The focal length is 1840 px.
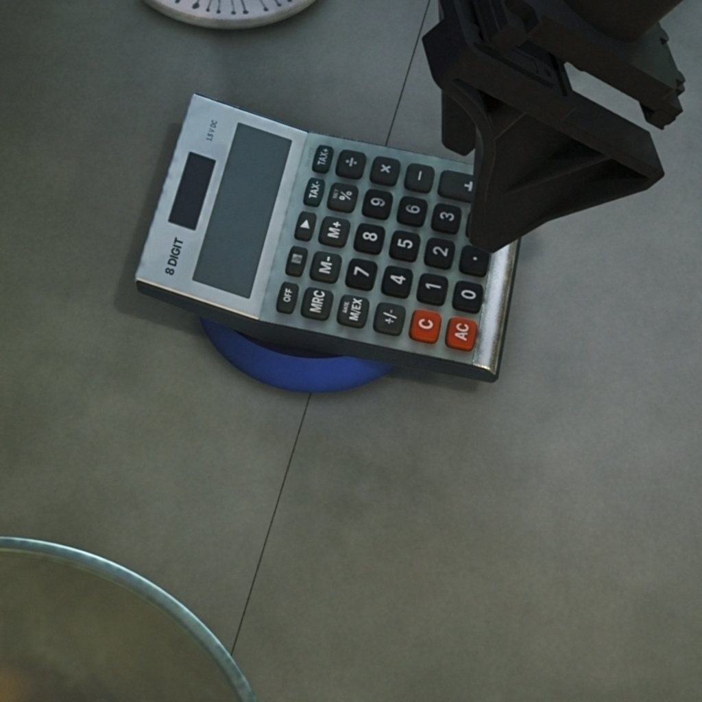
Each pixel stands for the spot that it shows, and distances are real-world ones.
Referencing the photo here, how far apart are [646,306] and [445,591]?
6.35 inches

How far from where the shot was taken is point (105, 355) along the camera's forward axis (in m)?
0.735

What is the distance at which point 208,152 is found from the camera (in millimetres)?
732

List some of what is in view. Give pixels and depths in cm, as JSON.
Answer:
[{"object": "silver calculator", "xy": [411, 266], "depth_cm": 71.9}]

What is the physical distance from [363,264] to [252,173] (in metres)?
0.061

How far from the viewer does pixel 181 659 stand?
0.592 metres

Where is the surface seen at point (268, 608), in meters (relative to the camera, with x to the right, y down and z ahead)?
(-0.030, 0.094, 0.674)

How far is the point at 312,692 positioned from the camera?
2.152ft

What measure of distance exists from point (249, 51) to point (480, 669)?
0.318 meters

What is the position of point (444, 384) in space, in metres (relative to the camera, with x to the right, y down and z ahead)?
(0.037, 0.013, 0.736)

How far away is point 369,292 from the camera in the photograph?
0.710 metres

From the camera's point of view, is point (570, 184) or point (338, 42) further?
point (338, 42)

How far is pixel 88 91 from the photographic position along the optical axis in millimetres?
816

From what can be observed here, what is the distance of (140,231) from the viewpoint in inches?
30.40

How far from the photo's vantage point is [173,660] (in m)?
0.596

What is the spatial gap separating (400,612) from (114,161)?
24.5 cm

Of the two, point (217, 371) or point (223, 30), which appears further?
point (223, 30)
